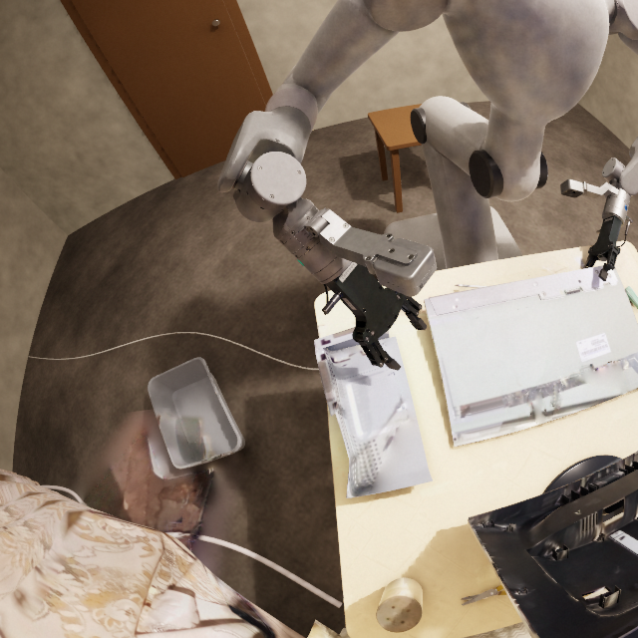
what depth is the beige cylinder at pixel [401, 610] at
31.2 cm.
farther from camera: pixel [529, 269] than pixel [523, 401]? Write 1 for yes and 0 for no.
1
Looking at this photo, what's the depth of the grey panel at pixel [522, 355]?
49.8 cm.
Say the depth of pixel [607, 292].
48.8 cm.
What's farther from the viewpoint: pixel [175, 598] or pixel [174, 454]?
Pixel [174, 454].
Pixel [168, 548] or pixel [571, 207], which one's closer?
Pixel [168, 548].
